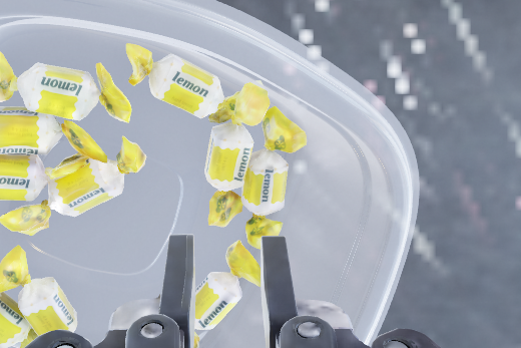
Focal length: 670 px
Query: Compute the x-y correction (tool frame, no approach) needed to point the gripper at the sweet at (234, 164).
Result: 0.2 centimeters right / 0.4 centimeters up.
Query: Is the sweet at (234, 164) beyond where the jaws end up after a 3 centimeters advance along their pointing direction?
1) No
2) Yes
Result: 2
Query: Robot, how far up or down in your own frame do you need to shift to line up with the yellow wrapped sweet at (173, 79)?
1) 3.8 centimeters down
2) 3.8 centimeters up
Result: 2
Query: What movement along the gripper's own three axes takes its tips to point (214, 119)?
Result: 0.5 centimeters left / 2.0 centimeters up / 5.9 centimeters forward.
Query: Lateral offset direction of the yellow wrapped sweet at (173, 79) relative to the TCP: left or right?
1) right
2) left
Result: 2
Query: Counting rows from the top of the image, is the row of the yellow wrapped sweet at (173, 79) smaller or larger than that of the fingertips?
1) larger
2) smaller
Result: 2
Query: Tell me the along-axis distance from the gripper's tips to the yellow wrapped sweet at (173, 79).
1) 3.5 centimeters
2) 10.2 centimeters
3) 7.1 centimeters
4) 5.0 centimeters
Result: 4
